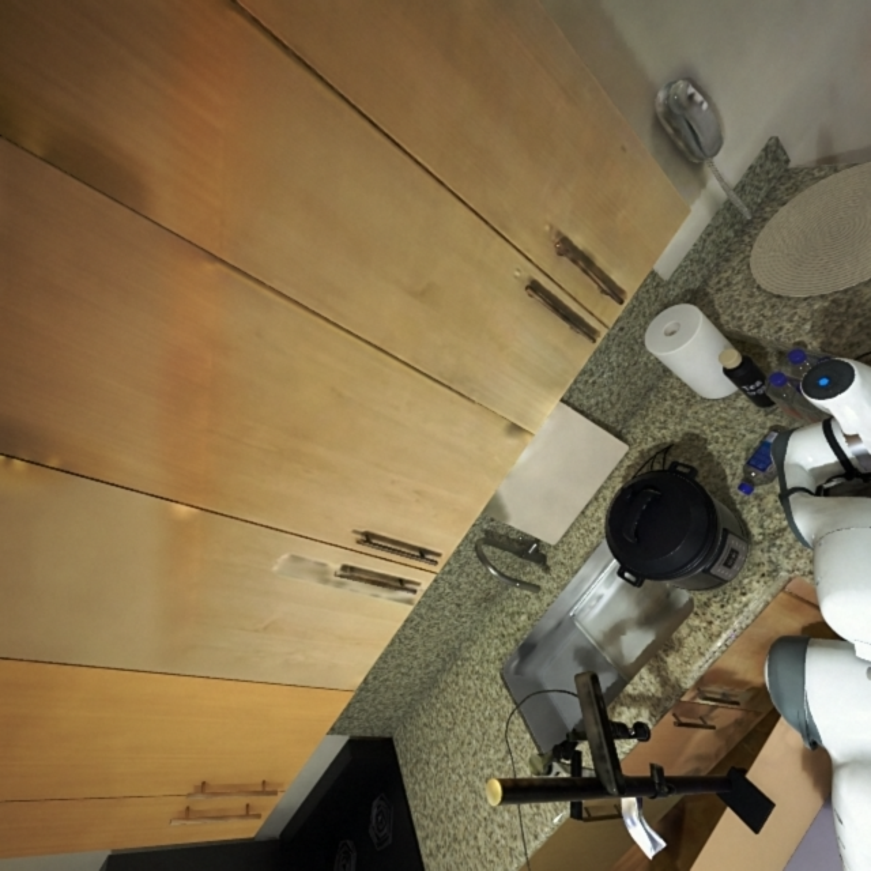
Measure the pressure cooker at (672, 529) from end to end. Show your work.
True size ≈ 31.4 cm
Edge pixels: (649, 471), (696, 590)
Apparent size = √((696 - 649)² + (590 - 471)²) = 128 px
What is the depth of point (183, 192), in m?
0.59
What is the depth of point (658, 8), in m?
0.99
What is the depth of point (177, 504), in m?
0.77
